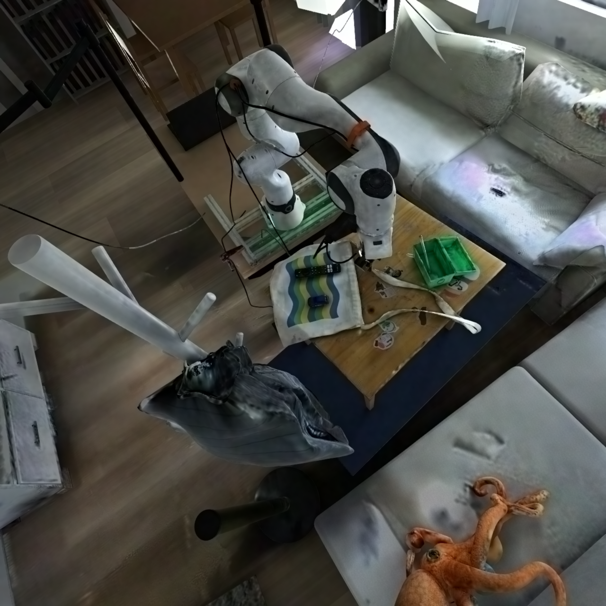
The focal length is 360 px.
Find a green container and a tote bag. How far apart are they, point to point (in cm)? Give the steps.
Green container: at (459, 263), depth ≈ 114.5 cm
Tote bag: at (316, 319), depth ≈ 115.2 cm
Offset in the image plane ≈ 48.5 cm
Depth offset = 115.2 − 114.5 = 0.7 cm
Distance = √(offset in the image plane² + depth offset²) = √(48.5² + 0.7²) = 48.5 cm
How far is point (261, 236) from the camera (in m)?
1.553
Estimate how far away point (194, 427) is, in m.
0.712
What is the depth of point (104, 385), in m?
2.267
